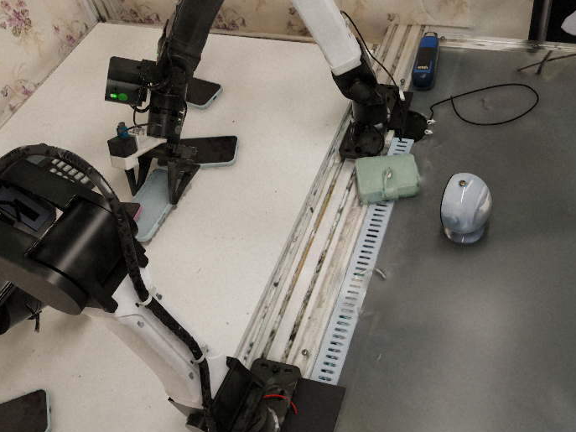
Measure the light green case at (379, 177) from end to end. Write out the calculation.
Actual size ~ 10.1 cm
Endpoints: (357, 181), (417, 173)
Size in the image = sqrt((417 - 357)**2 + (181 - 173)**2) = 61 px
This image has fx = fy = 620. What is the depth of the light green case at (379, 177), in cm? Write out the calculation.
Distance = focal length * actual size / size in the image = 620 * 10.1 / 61 = 102.7 cm
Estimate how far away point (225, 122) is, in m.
1.201
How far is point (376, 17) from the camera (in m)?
1.351
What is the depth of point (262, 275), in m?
0.964
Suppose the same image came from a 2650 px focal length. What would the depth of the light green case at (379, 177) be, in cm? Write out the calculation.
Distance = focal length * actual size / size in the image = 2650 * 10.1 / 61 = 438.8 cm
